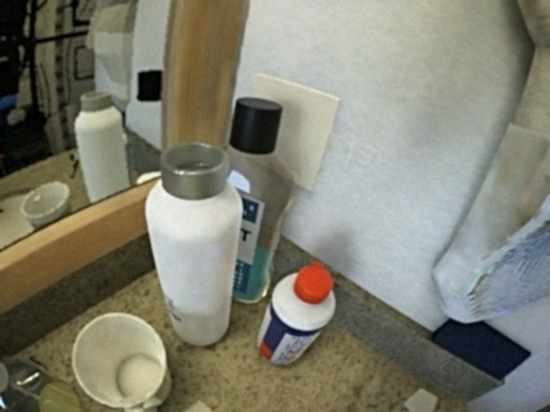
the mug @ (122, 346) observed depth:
21.2cm.
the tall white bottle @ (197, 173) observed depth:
14.6cm.
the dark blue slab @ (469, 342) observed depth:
21.1cm.
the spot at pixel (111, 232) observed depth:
25.5cm.
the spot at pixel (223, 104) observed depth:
30.7cm.
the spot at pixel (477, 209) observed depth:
15.0cm.
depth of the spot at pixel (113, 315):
18.8cm.
